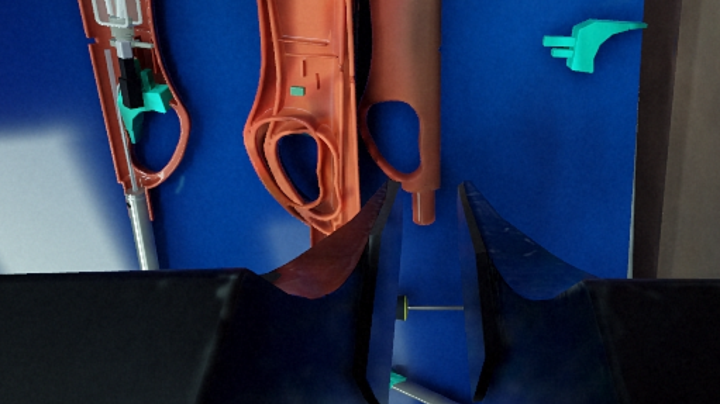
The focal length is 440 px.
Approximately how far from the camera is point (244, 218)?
252mm

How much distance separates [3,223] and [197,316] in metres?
0.30

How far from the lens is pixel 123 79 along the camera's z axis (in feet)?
0.66

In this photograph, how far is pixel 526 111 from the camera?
196 mm

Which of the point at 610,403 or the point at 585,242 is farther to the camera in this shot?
the point at 585,242

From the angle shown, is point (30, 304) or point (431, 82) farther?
point (431, 82)

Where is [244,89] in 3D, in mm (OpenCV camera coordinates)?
(-51, -53, 215)

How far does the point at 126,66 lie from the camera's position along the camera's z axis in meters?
0.20

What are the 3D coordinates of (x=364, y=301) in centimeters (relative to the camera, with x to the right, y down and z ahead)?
(0.2, 1.9, 8.9)

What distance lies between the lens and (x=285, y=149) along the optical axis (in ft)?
0.74

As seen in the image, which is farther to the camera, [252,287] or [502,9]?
[502,9]

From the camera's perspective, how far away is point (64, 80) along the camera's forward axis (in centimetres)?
22.8

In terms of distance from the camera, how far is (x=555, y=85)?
0.19 m

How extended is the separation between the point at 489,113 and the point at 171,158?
160mm

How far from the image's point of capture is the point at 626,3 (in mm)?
166

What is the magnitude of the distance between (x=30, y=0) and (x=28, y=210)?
11.3 centimetres

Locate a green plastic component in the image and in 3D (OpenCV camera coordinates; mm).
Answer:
(579,45), at (92, -66, 169)

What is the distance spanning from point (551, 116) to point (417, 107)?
0.209ft
